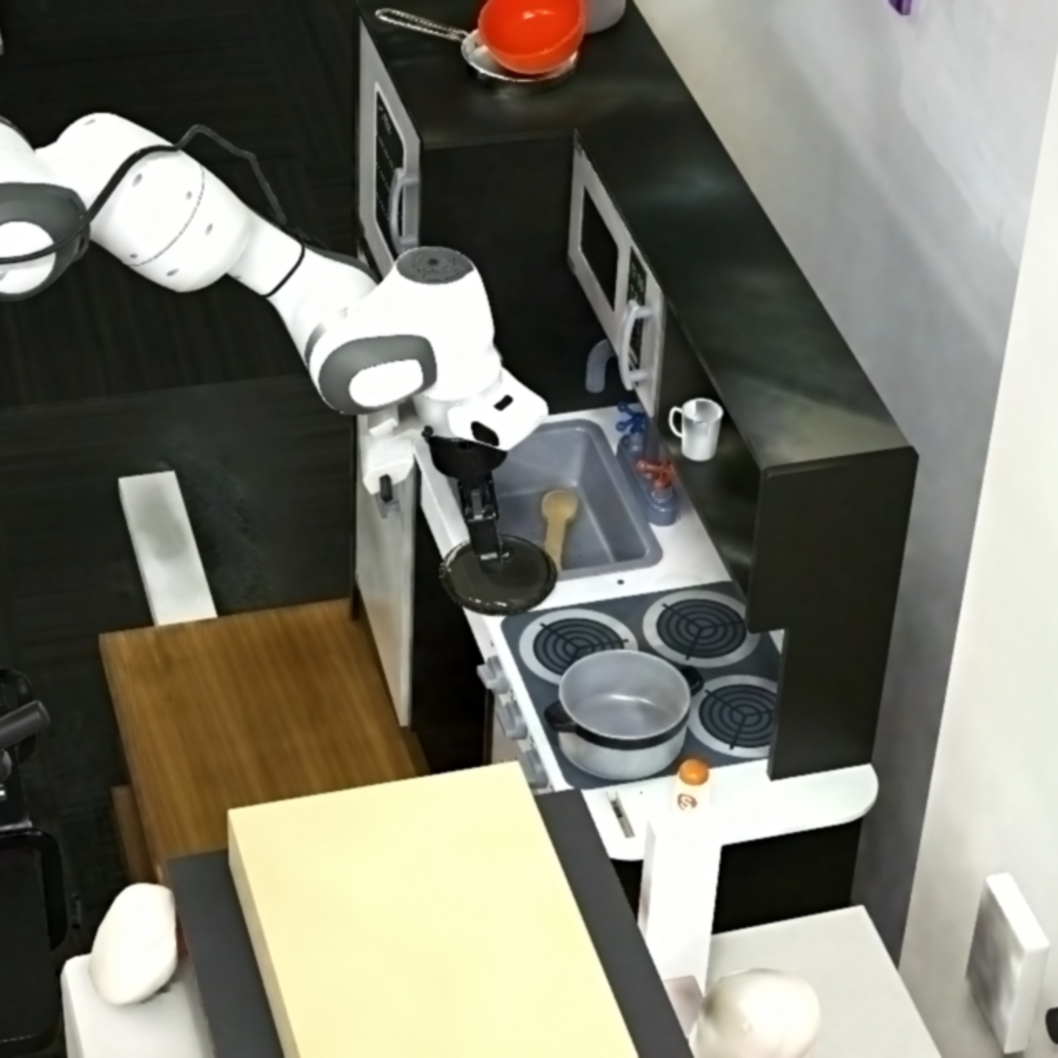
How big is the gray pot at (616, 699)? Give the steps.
Actual size ≈ 12.5 cm
Edge pixels: (559, 689), (684, 734)
Size in the image = √((684 − 559)² + (734 − 689)²) = 133 px
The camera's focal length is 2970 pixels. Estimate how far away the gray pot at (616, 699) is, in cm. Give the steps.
Distance from the camera = focal length × actual size / size in the image = 2970 × 12.5 / 133 = 279.1 cm
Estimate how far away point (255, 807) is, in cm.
204.2
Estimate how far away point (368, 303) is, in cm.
275.7
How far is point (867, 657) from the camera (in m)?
2.738
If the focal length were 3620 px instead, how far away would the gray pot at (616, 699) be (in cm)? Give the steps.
Distance from the camera = focal length × actual size / size in the image = 3620 × 12.5 / 133 = 340.2 cm
